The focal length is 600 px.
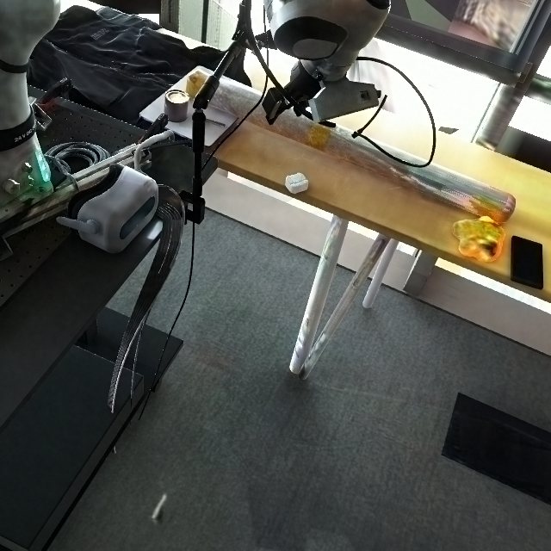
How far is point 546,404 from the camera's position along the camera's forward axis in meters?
1.966

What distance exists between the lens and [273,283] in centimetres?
212.8

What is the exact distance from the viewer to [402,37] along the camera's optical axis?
1.565m

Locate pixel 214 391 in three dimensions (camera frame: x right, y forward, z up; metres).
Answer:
(-0.183, 1.811, -0.349)

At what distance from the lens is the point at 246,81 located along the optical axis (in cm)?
163.6

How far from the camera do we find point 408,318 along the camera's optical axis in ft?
6.943

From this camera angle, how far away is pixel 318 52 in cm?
91.0

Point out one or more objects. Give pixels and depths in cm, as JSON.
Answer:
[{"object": "dark phone", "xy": [521, 265], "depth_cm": 133.4}]

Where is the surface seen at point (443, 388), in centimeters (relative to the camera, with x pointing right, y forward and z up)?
(54.5, 194.4, -36.6)

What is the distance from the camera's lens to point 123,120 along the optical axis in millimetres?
1468

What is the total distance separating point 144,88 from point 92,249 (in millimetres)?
596

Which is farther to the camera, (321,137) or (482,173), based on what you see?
(482,173)

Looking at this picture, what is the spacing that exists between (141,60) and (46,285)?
804mm

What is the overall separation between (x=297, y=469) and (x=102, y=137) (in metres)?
1.025

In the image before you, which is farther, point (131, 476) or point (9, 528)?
point (131, 476)

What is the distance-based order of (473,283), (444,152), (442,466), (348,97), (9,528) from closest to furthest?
(348,97)
(9,528)
(444,152)
(442,466)
(473,283)

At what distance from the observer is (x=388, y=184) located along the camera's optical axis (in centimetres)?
146.8

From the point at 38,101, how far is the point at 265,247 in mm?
1045
